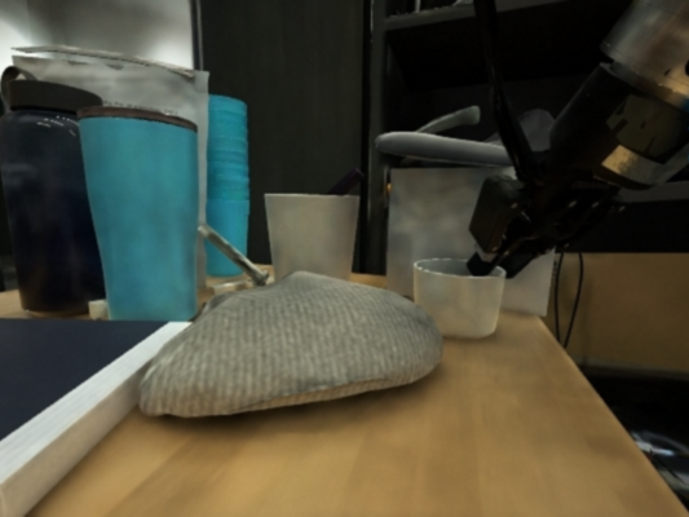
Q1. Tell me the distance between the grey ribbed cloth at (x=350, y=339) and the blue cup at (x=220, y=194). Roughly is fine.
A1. 14 inches.

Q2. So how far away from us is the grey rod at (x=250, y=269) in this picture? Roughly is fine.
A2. 13 inches.

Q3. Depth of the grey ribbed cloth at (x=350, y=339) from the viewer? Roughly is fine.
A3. 7 inches.

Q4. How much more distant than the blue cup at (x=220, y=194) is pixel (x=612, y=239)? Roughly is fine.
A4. 22 inches.

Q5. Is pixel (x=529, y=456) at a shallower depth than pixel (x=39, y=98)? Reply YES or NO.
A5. YES.

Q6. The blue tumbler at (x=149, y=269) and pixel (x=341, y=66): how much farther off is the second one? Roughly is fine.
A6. 19 inches.

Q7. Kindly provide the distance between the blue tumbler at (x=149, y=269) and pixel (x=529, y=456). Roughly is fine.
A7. 11 inches.

